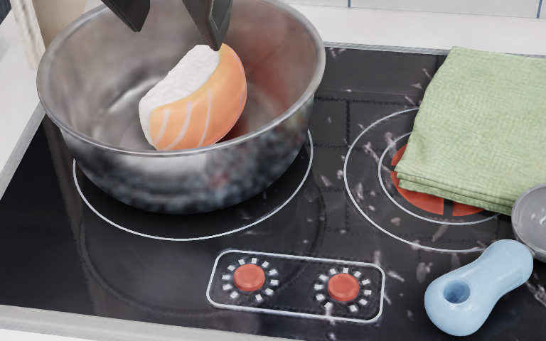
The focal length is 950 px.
How far is pixel (446, 153) from where the picture was taken? A rough figure will do.

41cm

Please verify whether the lens is less than 70cm from pixel (229, 121). Return a boolean.

True

Which one's further back, the grey spoon at (497, 269) or pixel (512, 60)?

Pixel (512, 60)

Distance, pixel (229, 121) to the grey spoon at (497, 269)? A rough figure will do.

14cm

